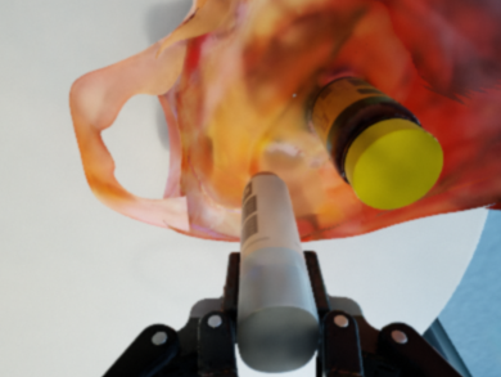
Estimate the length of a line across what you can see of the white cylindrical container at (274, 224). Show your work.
Actual span ~ 2.8 cm
Opposite edges: (240, 229), (295, 222)
Span in the image = sqrt((295 - 240)**2 + (229 - 222)**2) = 55 px
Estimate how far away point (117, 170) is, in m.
0.25
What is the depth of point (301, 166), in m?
0.24
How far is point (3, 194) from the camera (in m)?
0.26
